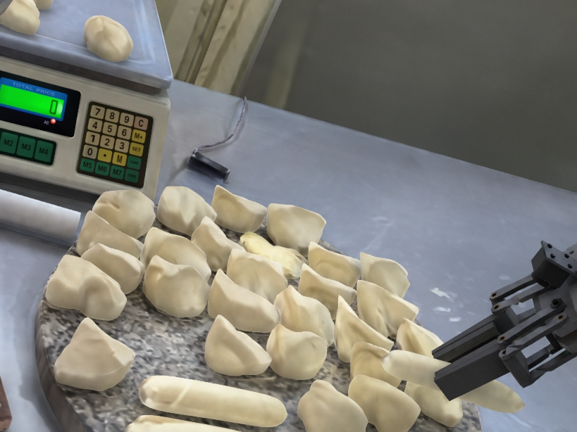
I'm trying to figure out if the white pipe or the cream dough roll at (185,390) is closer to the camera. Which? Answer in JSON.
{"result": "cream dough roll"}
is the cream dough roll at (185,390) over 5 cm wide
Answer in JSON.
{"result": false}
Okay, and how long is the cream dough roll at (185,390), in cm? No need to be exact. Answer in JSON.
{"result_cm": 12}
